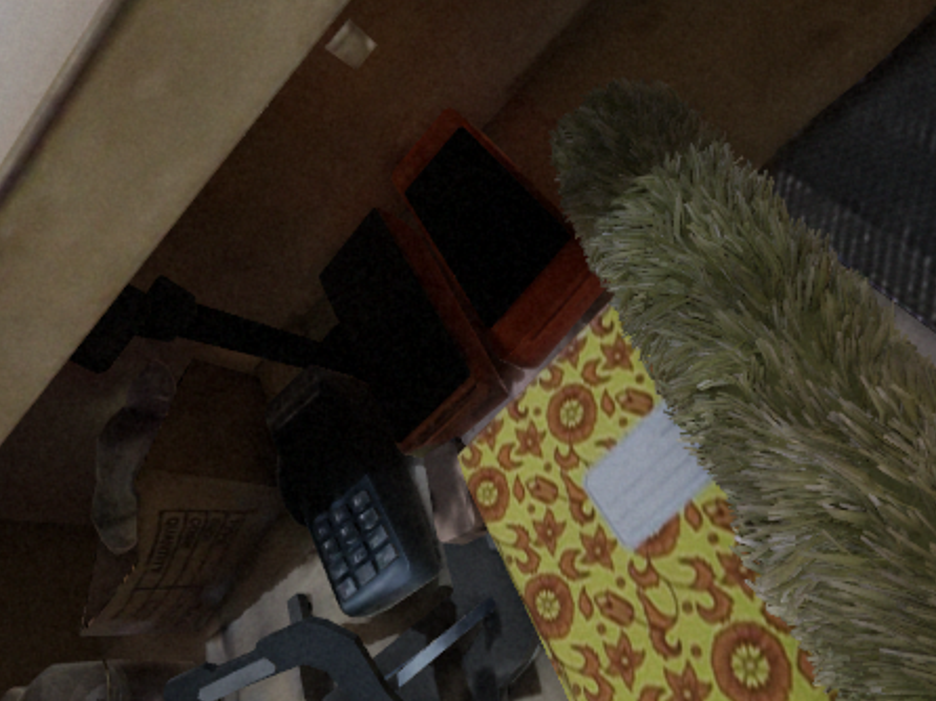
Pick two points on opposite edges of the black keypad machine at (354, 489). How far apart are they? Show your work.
True size ≈ 17.3 cm
Opposite edges: (306, 367), (399, 602)
Size in the image = √((399 - 306)² + (602 - 367)²) = 253 px
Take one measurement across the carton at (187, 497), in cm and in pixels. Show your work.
True size ≈ 23.4 cm
Opposite edges: (176, 631), (200, 361)
Size in the image = √((200 - 176)² + (631 - 361)²) = 271 px
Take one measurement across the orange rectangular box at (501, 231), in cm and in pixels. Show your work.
True size ≈ 8.9 cm
Opposite edges: (443, 267), (553, 201)
Size in the image = √((553 - 443)² + (267 - 201)²) = 128 px
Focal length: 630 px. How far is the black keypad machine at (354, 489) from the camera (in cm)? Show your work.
Depth = focal length · true size / size in the image = 630 · 17.3 / 253 = 43.1 cm
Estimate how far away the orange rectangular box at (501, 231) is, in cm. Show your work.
Depth = focal length · true size / size in the image = 630 · 8.9 / 128 = 43.8 cm
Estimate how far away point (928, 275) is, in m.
0.286
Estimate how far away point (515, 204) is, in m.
0.406
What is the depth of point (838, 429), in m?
0.212
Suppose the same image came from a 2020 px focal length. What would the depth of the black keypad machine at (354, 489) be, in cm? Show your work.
Depth = focal length · true size / size in the image = 2020 · 17.3 / 253 = 138.1 cm
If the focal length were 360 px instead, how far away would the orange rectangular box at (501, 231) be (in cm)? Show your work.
Depth = focal length · true size / size in the image = 360 · 8.9 / 128 = 25.0 cm
